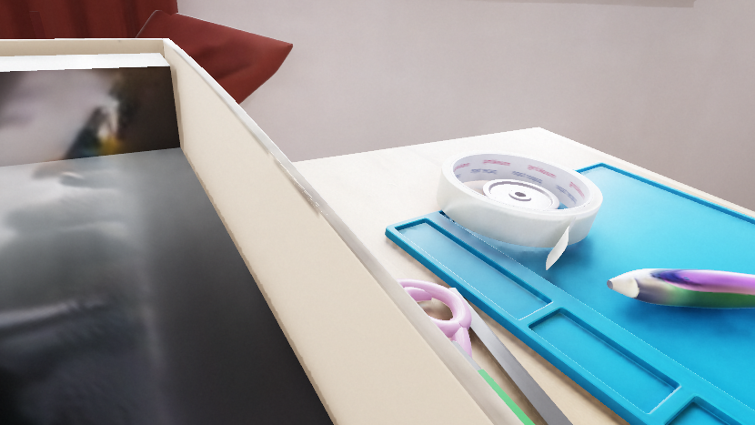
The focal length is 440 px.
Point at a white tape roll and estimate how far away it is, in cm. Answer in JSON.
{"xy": [518, 167], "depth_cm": 31.6}
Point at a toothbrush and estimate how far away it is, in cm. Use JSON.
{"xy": [643, 285], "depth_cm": 20.7}
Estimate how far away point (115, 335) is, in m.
0.10
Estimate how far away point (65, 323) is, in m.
0.10
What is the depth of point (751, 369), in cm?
18.5
